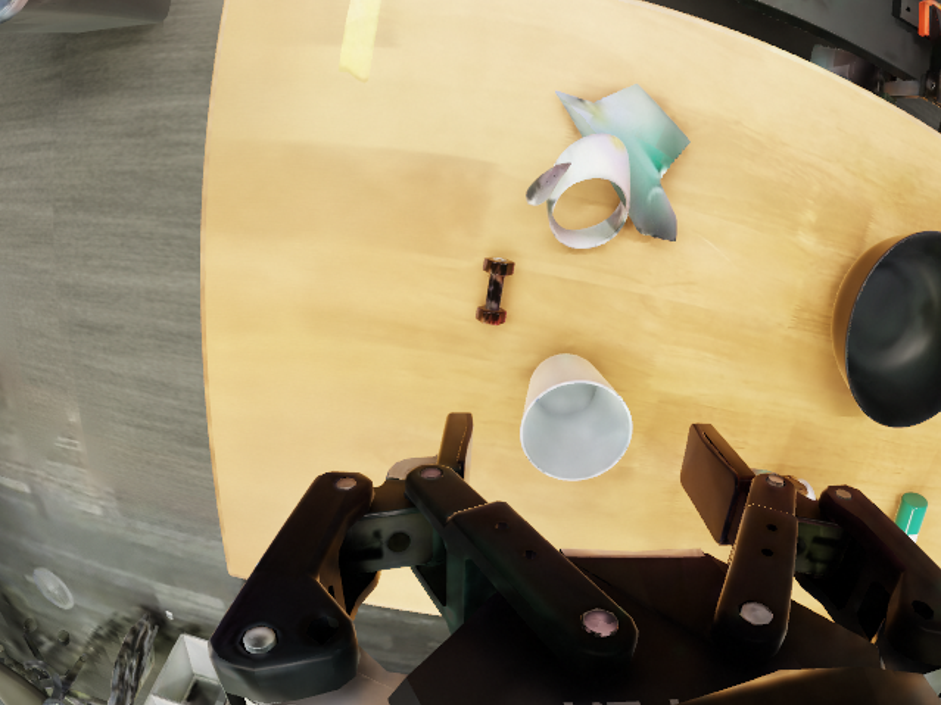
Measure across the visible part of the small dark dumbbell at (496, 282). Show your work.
True size ≈ 5.0 cm
Endpoints: (490, 324), (500, 257)
Size in the image = √((500 - 490)² + (324 - 257)²) = 68 px
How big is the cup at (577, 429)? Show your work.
True size ≈ 8.6 cm
Endpoints: (530, 382), (614, 465)
Size in the image = √((614 - 530)² + (465 - 382)²) = 118 px
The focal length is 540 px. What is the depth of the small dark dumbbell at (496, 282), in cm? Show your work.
Distance from the camera = focal length · true size / size in the image = 540 · 5.0 / 68 = 39.7 cm
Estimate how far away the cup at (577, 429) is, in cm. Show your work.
Distance from the camera = focal length · true size / size in the image = 540 · 8.6 / 118 = 39.4 cm
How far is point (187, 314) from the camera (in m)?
1.17
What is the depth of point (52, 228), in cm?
104.2
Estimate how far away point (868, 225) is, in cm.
35.9
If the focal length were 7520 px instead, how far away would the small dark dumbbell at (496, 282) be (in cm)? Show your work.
Distance from the camera = focal length · true size / size in the image = 7520 · 5.0 / 68 = 552.9 cm
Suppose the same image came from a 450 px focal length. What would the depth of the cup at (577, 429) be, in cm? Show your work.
Distance from the camera = focal length · true size / size in the image = 450 · 8.6 / 118 = 32.8 cm
